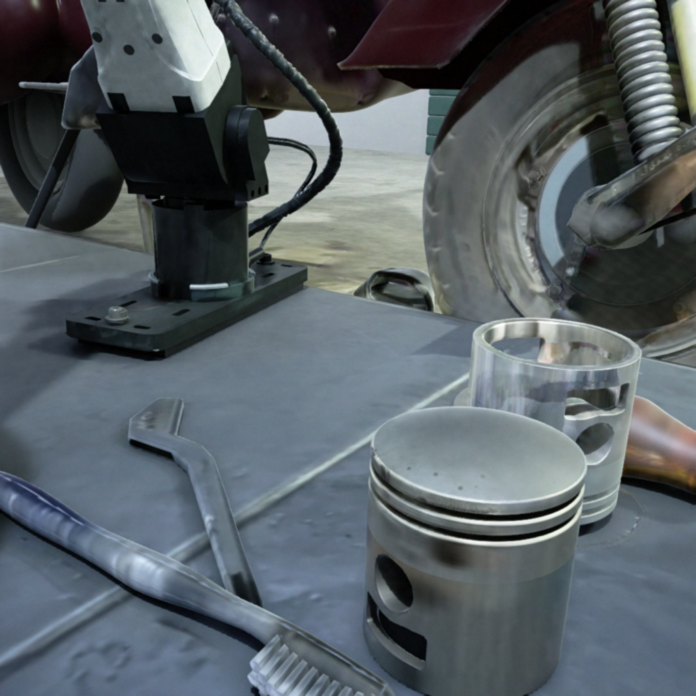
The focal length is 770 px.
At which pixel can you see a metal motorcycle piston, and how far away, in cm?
[491,500], 18.0 cm

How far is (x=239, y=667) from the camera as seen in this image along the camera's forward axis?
0.685 ft

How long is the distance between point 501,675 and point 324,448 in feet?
0.506

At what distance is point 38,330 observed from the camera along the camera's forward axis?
18.91 inches

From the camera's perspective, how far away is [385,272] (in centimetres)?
107.7

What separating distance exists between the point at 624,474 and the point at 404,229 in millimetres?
1454

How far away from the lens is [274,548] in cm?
26.3

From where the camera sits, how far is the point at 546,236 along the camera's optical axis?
0.763 m

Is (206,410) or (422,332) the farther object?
(422,332)

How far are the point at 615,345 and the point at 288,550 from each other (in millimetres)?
141

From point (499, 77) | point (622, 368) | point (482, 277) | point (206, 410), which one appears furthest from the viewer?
point (482, 277)

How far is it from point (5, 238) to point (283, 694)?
67.3cm

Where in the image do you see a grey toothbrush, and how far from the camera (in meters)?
(300,654), 0.193 meters

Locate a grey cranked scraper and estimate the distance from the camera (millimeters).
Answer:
(152, 425), 340 millimeters

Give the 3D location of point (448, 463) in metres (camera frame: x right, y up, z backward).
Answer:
(0.025, -0.029, -0.190)

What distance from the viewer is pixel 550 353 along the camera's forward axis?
0.306m

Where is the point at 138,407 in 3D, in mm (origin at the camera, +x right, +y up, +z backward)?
(-102, -29, -372)

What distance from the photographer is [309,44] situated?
847 mm

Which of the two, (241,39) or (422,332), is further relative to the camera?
(241,39)

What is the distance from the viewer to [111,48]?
39.9 cm
